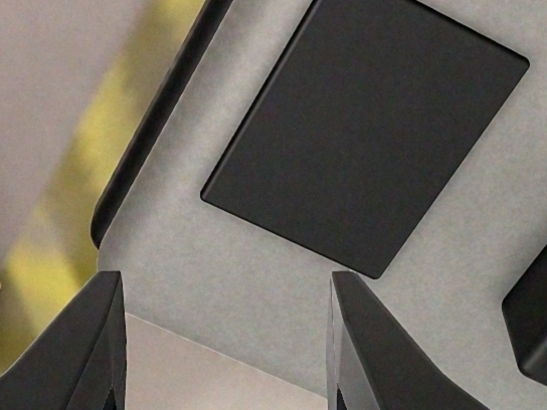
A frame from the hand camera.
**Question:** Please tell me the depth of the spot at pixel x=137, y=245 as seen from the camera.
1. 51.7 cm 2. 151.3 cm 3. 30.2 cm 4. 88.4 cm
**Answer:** 4. 88.4 cm

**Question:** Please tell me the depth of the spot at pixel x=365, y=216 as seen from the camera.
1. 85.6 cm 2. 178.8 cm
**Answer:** 1. 85.6 cm

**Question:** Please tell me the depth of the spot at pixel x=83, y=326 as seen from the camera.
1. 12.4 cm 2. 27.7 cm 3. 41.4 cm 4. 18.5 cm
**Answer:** 1. 12.4 cm

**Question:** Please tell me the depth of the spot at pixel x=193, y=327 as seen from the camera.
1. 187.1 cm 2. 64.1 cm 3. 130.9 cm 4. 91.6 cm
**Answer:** 4. 91.6 cm

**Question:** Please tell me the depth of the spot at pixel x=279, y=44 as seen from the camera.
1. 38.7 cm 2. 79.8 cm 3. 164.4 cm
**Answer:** 2. 79.8 cm

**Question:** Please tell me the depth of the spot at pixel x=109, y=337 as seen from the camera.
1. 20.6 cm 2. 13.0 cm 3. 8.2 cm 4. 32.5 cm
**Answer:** 2. 13.0 cm

